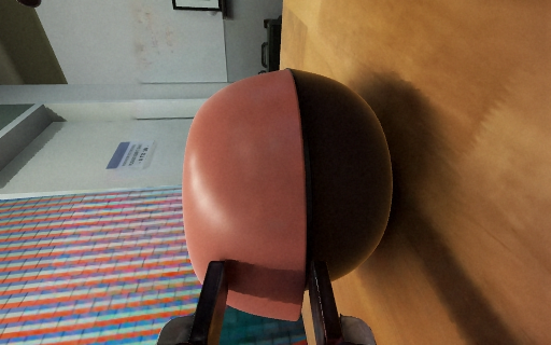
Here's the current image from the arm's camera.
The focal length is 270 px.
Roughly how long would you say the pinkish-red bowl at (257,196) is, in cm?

Along its longest axis, the pinkish-red bowl at (257,196) measures 12.7 cm.

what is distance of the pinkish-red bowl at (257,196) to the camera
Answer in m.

The distance between the lens and the pinkish-red bowl at (257,196) is 0.119 m.

